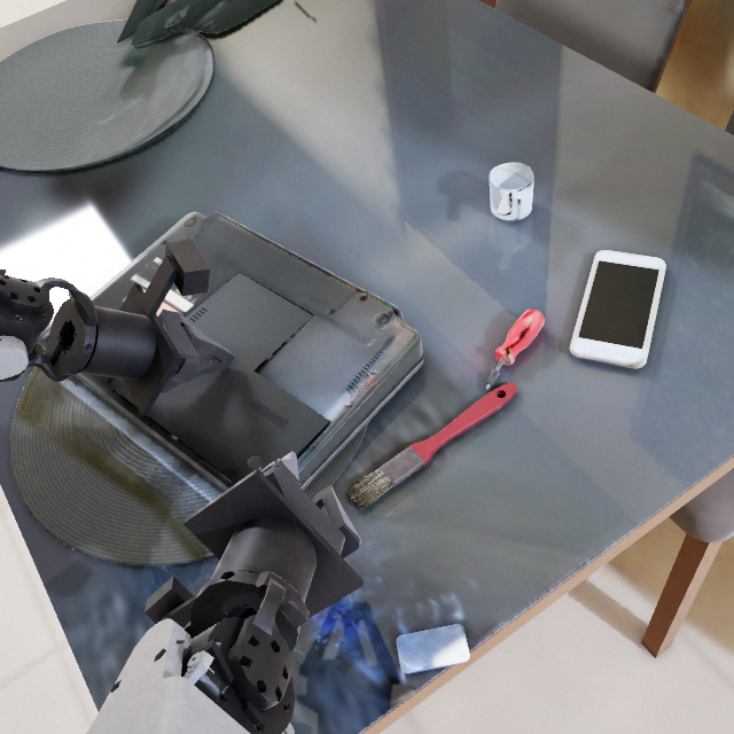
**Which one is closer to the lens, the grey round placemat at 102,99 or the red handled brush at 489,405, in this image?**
The red handled brush, it seems.

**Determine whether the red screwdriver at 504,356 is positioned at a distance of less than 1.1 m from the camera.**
yes

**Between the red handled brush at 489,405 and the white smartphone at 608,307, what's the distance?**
Roughly 0.166 m.

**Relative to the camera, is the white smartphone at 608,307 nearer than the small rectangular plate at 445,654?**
no

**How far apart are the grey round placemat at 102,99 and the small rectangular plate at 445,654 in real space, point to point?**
They're about 0.935 m apart.

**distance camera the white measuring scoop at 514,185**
Close to 0.947 m.

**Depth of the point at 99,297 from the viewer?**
0.888 m.

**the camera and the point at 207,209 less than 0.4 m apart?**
no

